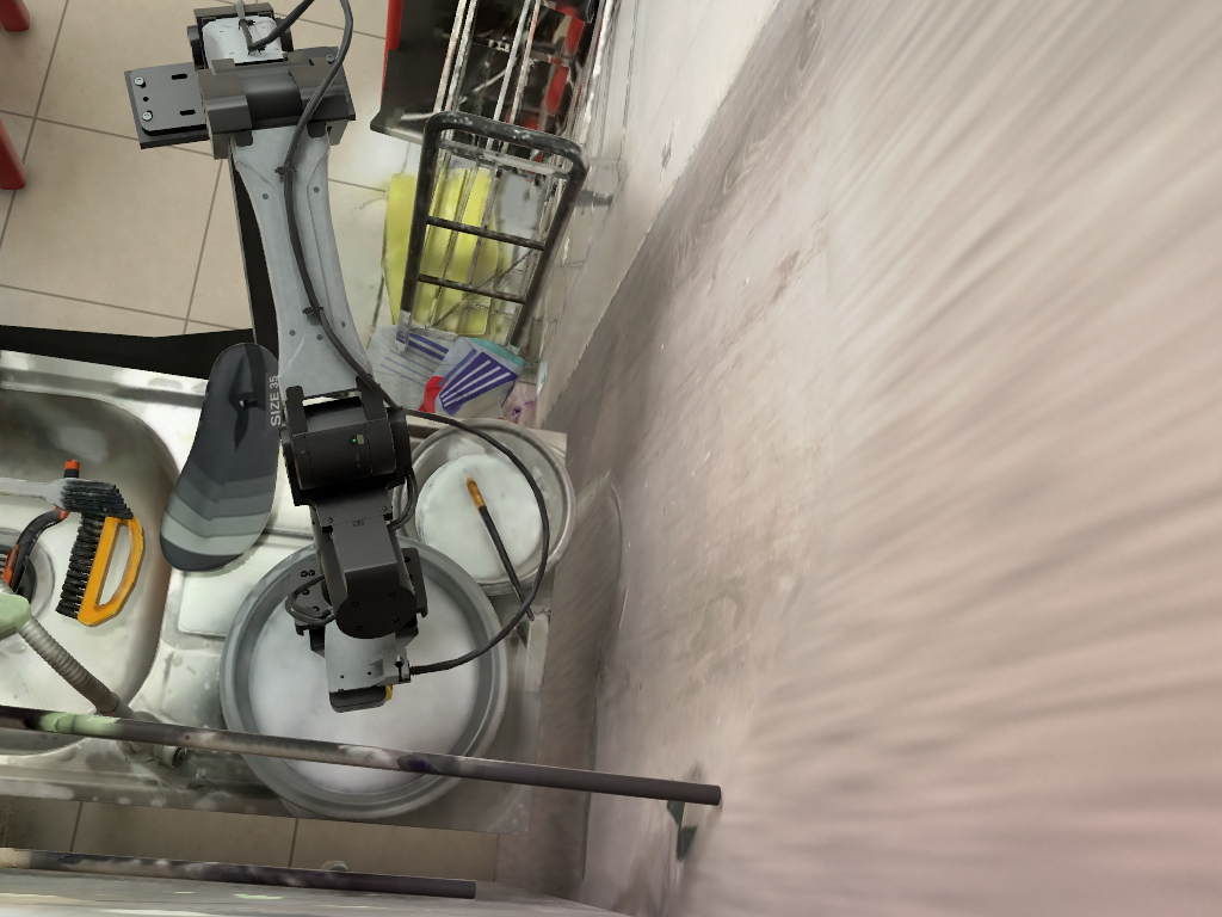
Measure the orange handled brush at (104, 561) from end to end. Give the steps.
True span ≈ 10.6 cm
Edges: (88, 626), (116, 518)
Span in pixels = √((116 − 88)² + (626 − 518)²) = 112 px
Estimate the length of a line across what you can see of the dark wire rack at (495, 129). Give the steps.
True span ≈ 18.4 cm
Edges: (419, 163), (582, 186)
Span in pixels = √((582 − 419)² + (186 − 163)²) = 165 px
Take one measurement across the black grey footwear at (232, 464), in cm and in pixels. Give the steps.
True span ≈ 20.9 cm
Edges: (196, 571), (271, 353)
Span in pixels = √((271 − 196)² + (571 − 353)²) = 231 px
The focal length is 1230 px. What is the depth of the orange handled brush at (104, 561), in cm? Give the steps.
Distance from the camera = focal length × true span ÷ span in pixels = 1230 × 10.6 ÷ 112 = 116.4 cm
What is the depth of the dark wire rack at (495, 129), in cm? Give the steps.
Distance from the camera = focal length × true span ÷ span in pixels = 1230 × 18.4 ÷ 165 = 137.2 cm
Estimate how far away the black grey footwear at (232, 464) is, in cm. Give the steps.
Distance from the camera = focal length × true span ÷ span in pixels = 1230 × 20.9 ÷ 231 = 111.3 cm
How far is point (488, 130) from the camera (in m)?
1.295
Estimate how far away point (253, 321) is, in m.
1.720
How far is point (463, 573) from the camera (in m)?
1.063
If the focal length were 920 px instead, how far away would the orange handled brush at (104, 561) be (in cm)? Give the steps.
Distance from the camera = focal length × true span ÷ span in pixels = 920 × 10.6 ÷ 112 = 87.1 cm
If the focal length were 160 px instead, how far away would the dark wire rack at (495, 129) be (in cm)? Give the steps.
Distance from the camera = focal length × true span ÷ span in pixels = 160 × 18.4 ÷ 165 = 17.8 cm
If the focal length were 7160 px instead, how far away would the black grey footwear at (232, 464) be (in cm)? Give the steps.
Distance from the camera = focal length × true span ÷ span in pixels = 7160 × 20.9 ÷ 231 = 647.8 cm
